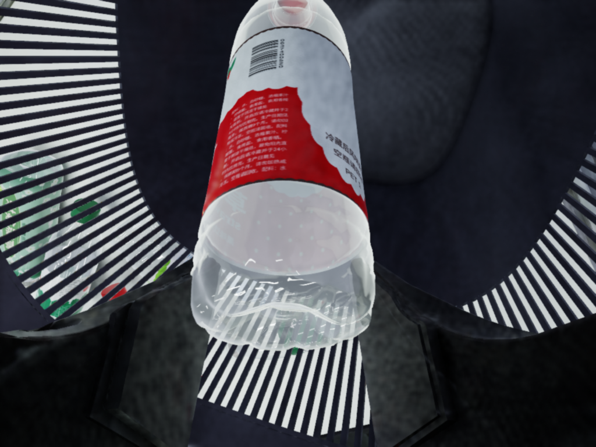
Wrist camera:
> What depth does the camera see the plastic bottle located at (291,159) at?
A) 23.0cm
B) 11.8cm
B
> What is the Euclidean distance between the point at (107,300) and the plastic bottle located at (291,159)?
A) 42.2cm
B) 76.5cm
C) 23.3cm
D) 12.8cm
D
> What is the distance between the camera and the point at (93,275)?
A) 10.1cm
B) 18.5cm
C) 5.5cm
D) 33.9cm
B
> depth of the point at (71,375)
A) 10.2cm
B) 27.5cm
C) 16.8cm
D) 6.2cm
D
